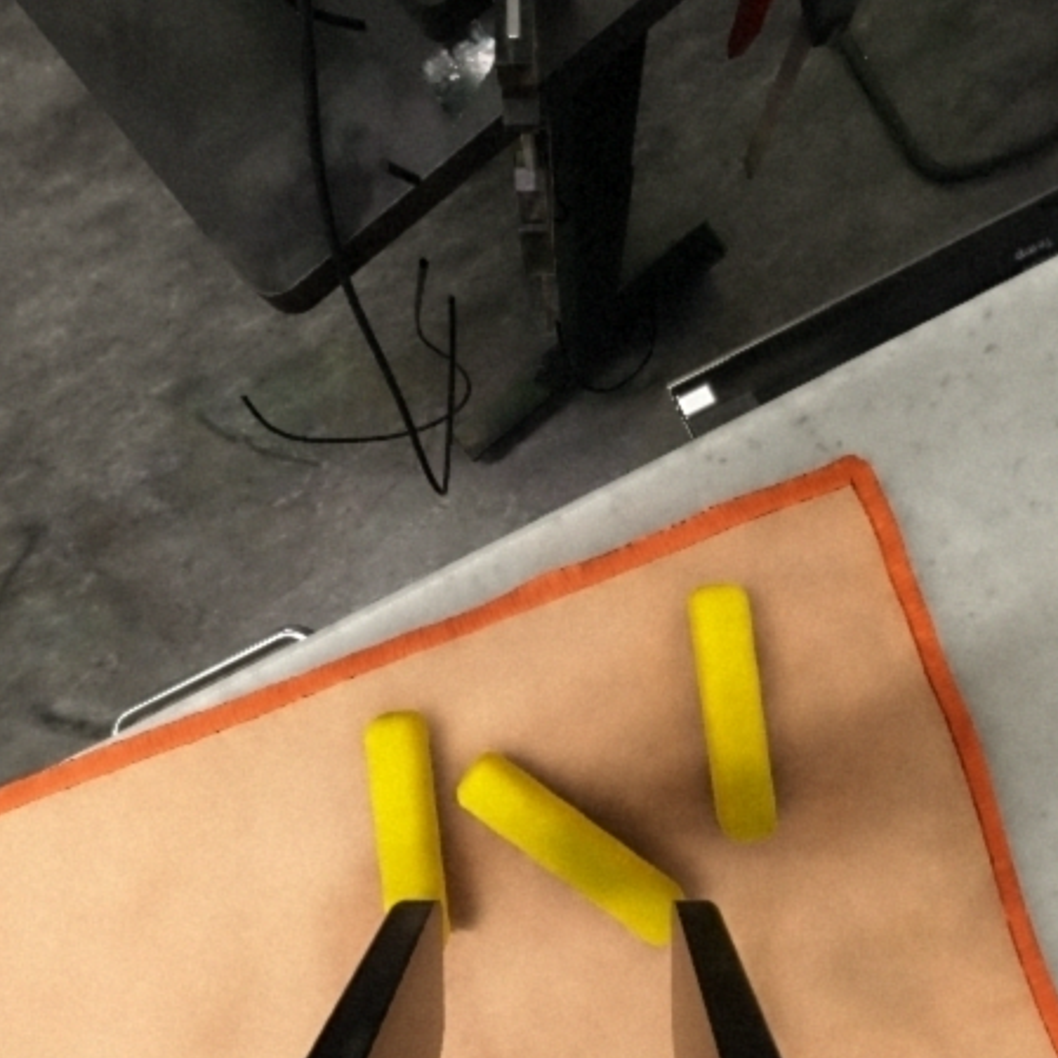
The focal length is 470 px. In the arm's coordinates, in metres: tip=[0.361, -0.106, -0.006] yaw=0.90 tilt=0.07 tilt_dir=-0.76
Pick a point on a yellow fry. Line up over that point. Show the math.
Yellow fry: pixel (724, 724)
Spot straight below the gripper: (563, 847)
Gap right in the image ≈ 0.032 m
Gap up in the image ≈ 0.025 m
Image right, in the arm's axes = (cos(yaw), sin(yaw)) = (cos(0.90), sin(0.90)) = (0.622, 0.783)
Image up, in the arm's axes = (-sin(yaw), cos(yaw)) = (-0.783, 0.622)
Move = gap right × image right + gap up × image up = 0.032 × (0.622, 0.783) + 0.025 × (-0.783, 0.622) = (0.000, 0.041) m
Target = tip + move = (0.361, -0.106) + (0.000, 0.041) = (0.361, -0.065) m
Distance to move = √(0.000² + 0.041²) = 0.041 m
Lined up before moving (within 0.02 m)? 0.041 ≥ 0.02, so no
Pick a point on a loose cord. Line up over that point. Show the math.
Loose cord: pixel (309, 93)
Spot straight below the gripper: (563, 847)
Gap right in the image ≈ -0.107 m
Gap up in the image ≈ 0.242 m
Image right, in the arm's axes = (cos(yaw), sin(yaw)) = (cos(0.90), sin(0.90)) = (0.622, 0.783)
Image up, in the arm's axes = (-sin(yaw), cos(yaw)) = (-0.783, 0.622)
Move = gap right × image right + gap up × image up = -0.107 × (0.622, 0.783) + 0.242 × (-0.783, 0.622) = (-0.256, 0.067) m
Target = tip + move = (0.361, -0.106) + (-0.256, 0.067) = (0.105, -0.039) m
Distance to move = √((-0.256)² + 0.067²) = 0.265 m
Lined up before moving (within 0.02 m)? 0.265 ≥ 0.02, so no
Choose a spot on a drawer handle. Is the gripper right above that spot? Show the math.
Drawer handle: pixel (295, 632)
Spot straight below the gripper: (563, 847)
Gap right in the image ≈ -0.129 m
Gap up in the image ≈ 0.020 m
Image right, in the arm's axes = (cos(yaw), sin(yaw)) = (cos(0.90), sin(0.90)) = (0.622, 0.783)
Image up, in the arm's axes = (-sin(yaw), cos(yaw)) = (-0.783, 0.622)
Move = gap right × image right + gap up × image up = -0.129 × (0.622, 0.783) + 0.020 × (-0.783, 0.622) = (-0.096, -0.089) m
Target = tip + move = (0.361, -0.106) + (-0.096, -0.089) = (0.265, -0.195) m
Distance to move = √((-0.096)² + (-0.089)²) = 0.131 m
Lined up (within 0.02 m)? 0.131 ≥ 0.02, so no
